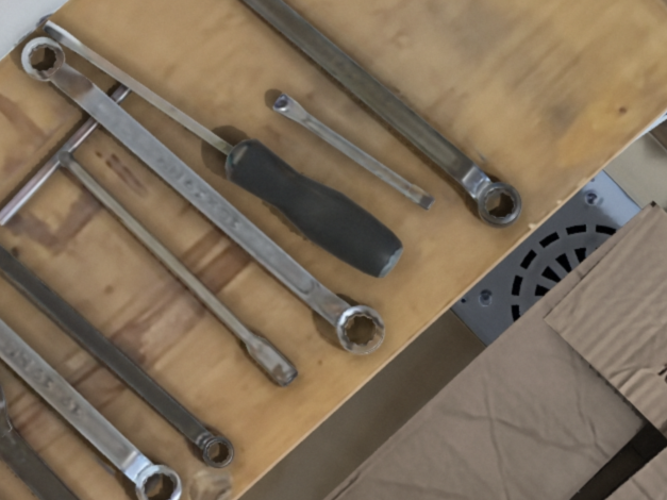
Along the camera's viewing axis, the offset ring spanner at column 479, row 192 is 5.1 feet out.
The black handled screwdriver at column 283, row 182 appears at a camera distance of 5.0 feet.
The estimated depth of the black ring spanner at column 173, row 412 from the camera is 5.0 feet.
The chrome ring spanner at column 212, row 206 is at a depth of 5.1 feet.
Of the point at column 304, row 316 and the point at column 533, row 251, the shallower in depth is the point at column 304, row 316.
The distance from the camera to the point at column 456, row 417 is 5.4 feet.
The depth of the point at column 222, row 19 is 5.2 feet.
